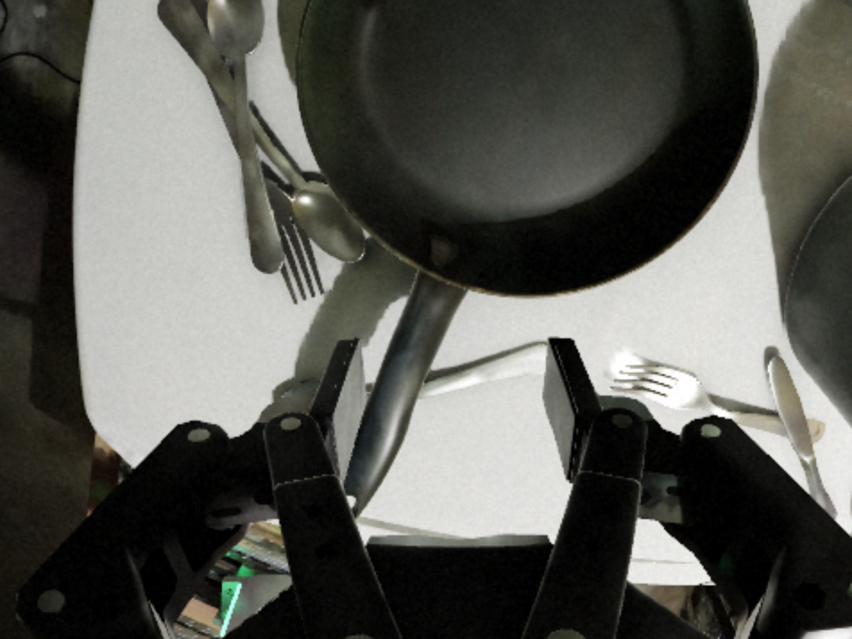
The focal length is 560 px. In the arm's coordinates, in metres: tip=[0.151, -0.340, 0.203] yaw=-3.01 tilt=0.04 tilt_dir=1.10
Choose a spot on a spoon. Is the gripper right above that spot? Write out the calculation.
Spoon: at (226, 24)
Where the gripper would land: (456, 221)
Error right in the picture ~ -0.114 m
Error up in the picture ~ 0.103 m
Picture right, in the arm's axes = (cos(yaw), sin(yaw)) = (cos(-3.01), sin(-3.01)) = (-0.991, -0.131)
Picture up, in the arm's axes = (-sin(yaw), cos(yaw)) = (0.131, -0.991)
Move = error right * picture right + error up * picture up = -0.114 * (-0.991, -0.131) + 0.103 * (0.131, -0.991) = (0.126, -0.087) m
Goal = tip + move = (0.151, -0.340) + (0.126, -0.087) = (0.277, -0.427) m
Distance to move = sqrt(0.126**2 + (-0.087)**2) = 0.153 m
Lined up (within 0.02 m)? 0.153 >= 0.02, so no
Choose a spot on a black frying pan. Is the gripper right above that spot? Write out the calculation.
Black frying pan: at (546, 85)
Where the gripper would land: (456, 221)
Error right in the picture ~ 0.042 m
Error up in the picture ~ 0.068 m
Picture right, in the arm's axes = (cos(yaw), sin(yaw)) = (cos(-3.01), sin(-3.01)) = (-0.991, -0.131)
Picture up, in the arm's axes = (-sin(yaw), cos(yaw)) = (0.131, -0.991)
Move = error right * picture right + error up * picture up = 0.042 * (-0.991, -0.131) + 0.068 * (0.131, -0.991) = (-0.033, -0.073) m
Goal = tip + move = (0.151, -0.340) + (-0.033, -0.073) = (0.118, -0.413) m
Distance to move = sqrt((-0.033)**2 + (-0.073)**2) = 0.080 m
Lined up (within 0.02 m)? 0.080 >= 0.02, so no
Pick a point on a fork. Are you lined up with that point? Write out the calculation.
Fork: at (280, 208)
Where the gripper would land: (456, 221)
Error right in the picture ~ -0.091 m
Error up in the picture ~ 0.006 m
Picture right, in the arm's axes = (cos(yaw), sin(yaw)) = (cos(-3.01), sin(-3.01)) = (-0.991, -0.131)
Picture up, in the arm's axes = (-sin(yaw), cos(yaw)) = (0.131, -0.991)
Move = error right * picture right + error up * picture up = -0.091 * (-0.991, -0.131) + 0.006 * (0.131, -0.991) = (0.091, 0.006) m
Goal = tip + move = (0.151, -0.340) + (0.091, 0.006) = (0.242, -0.334) m
Distance to move = sqrt(0.091**2 + 0.006**2) = 0.091 m
Lined up (within 0.02 m)? 0.091 >= 0.02, so no
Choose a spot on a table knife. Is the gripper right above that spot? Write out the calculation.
Table knife: at (799, 428)
Where the gripper would land: (456, 221)
Error right in the picture ~ 0.244 m
Error up in the picture ~ -0.145 m
Picture right, in the arm's axes = (cos(yaw), sin(yaw)) = (cos(-3.01), sin(-3.01)) = (-0.991, -0.131)
Picture up, in the arm's axes = (-sin(yaw), cos(yaw)) = (0.131, -0.991)
Move = error right * picture right + error up * picture up = 0.244 * (-0.991, -0.131) + (-0.145) * (0.131, -0.991) = (-0.261, 0.112) m
Goal = tip + move = (0.151, -0.340) + (-0.261, 0.112) = (-0.110, -0.228) m
Distance to move = sqrt((-0.261)**2 + 0.112**2) = 0.284 m
Lined up (within 0.02 m)? 0.284 >= 0.02, so no
